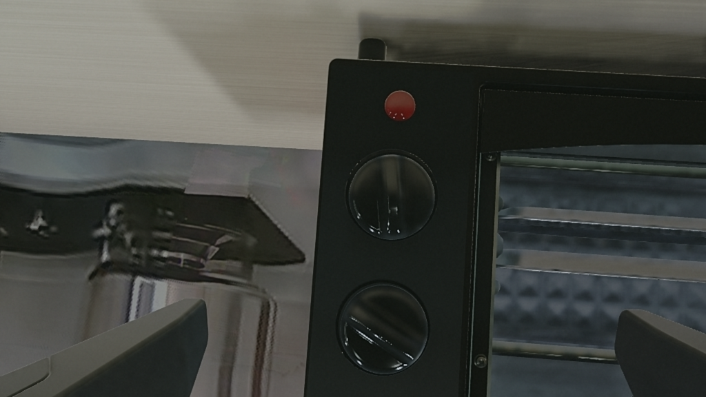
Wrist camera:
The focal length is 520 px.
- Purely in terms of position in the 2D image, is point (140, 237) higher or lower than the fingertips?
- Higher
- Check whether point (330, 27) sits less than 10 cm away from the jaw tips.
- No
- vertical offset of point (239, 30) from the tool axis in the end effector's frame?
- Up 6.6 cm
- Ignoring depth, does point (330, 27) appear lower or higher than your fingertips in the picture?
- Higher
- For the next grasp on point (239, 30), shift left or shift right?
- Left
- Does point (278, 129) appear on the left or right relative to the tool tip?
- Left
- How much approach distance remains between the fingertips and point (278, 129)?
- 36.8 cm
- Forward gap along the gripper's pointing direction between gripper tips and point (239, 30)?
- 17.0 cm
